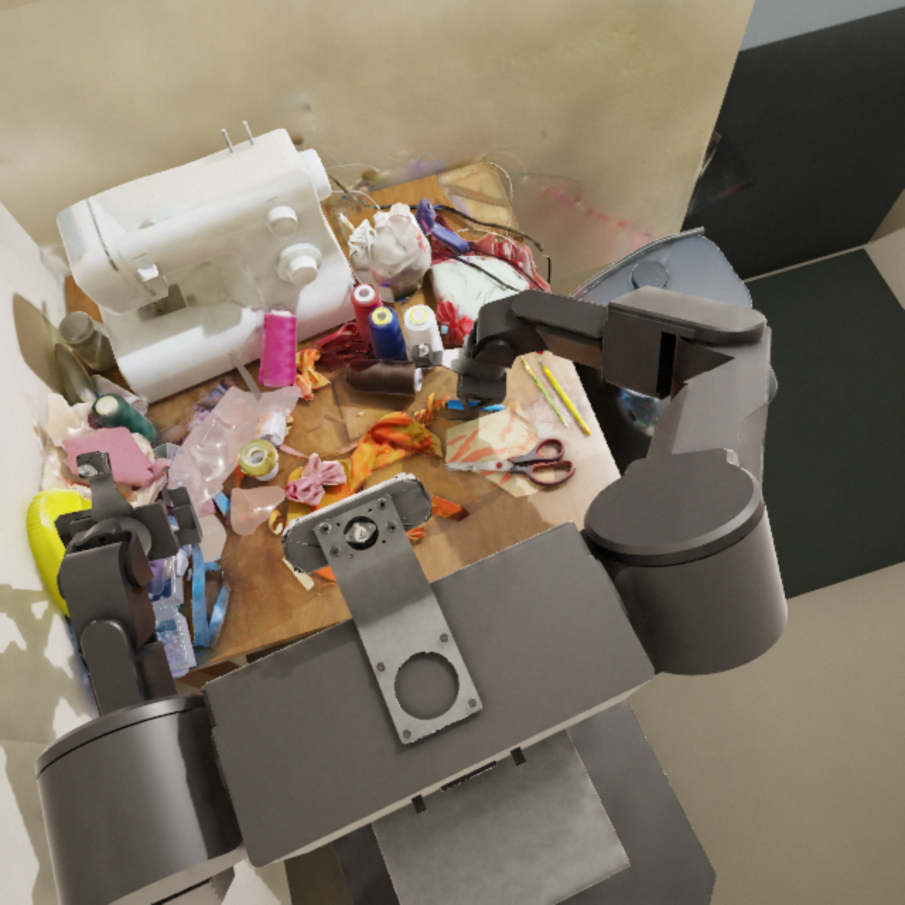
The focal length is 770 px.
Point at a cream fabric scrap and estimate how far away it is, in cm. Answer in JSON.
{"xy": [482, 431], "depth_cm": 118.2}
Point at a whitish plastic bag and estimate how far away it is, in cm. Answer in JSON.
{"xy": [393, 269], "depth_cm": 122.8}
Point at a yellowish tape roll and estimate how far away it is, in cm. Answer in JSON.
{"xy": [258, 446], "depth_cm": 114.5}
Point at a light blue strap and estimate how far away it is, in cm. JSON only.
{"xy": [205, 634], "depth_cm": 106.7}
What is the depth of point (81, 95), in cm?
108.4
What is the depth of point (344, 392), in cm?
122.8
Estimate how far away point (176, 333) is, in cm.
119.3
